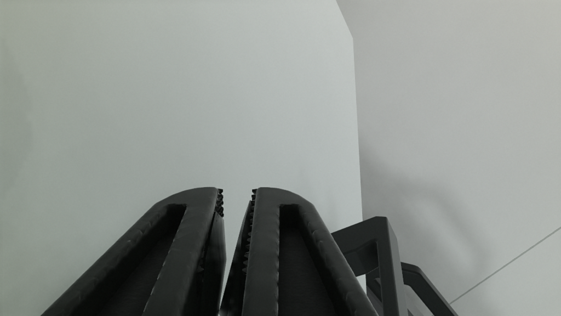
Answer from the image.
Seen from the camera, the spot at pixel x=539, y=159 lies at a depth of 0.876 m.
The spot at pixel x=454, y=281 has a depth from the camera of 0.961 m.
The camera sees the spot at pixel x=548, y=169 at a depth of 0.881 m.
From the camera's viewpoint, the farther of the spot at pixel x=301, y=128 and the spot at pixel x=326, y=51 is the spot at pixel x=326, y=51.
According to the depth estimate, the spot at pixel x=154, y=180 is 0.138 m from the camera.
